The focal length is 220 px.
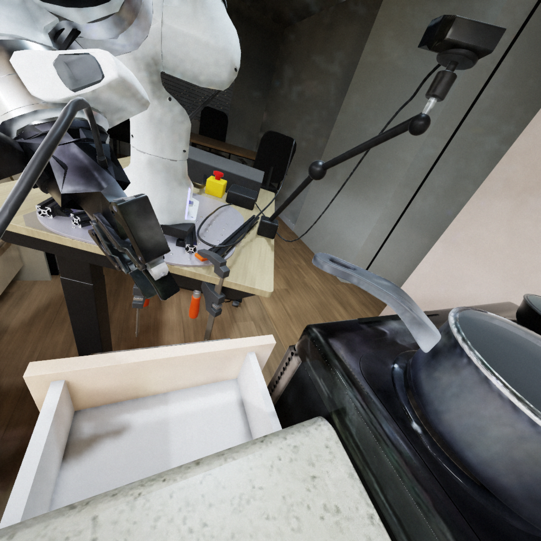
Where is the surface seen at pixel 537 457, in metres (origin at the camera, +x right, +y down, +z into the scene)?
(0.191, 0.133, 0.159)

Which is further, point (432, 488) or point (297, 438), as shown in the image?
point (297, 438)

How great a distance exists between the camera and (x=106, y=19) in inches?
7.14

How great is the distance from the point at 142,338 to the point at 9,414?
0.494 metres

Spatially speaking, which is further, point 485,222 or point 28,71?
point 485,222

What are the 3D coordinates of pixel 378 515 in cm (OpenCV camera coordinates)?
(9.9, 22.4, 20.4)

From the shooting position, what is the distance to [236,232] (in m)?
0.631

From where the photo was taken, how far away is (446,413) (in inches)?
8.24

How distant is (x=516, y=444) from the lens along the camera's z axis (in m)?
0.167

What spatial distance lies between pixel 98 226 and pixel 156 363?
18.6cm

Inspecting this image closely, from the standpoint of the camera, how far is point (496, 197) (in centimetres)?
131.3

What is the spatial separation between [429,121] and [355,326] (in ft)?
1.086

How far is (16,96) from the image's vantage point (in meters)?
0.165

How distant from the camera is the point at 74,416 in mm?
294

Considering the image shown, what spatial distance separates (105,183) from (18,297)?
155.1cm

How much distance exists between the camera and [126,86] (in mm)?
189

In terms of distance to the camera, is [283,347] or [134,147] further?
[283,347]

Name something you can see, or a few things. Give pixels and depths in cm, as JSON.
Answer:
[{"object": "dark pot", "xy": [442, 385], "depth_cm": 21.8}]
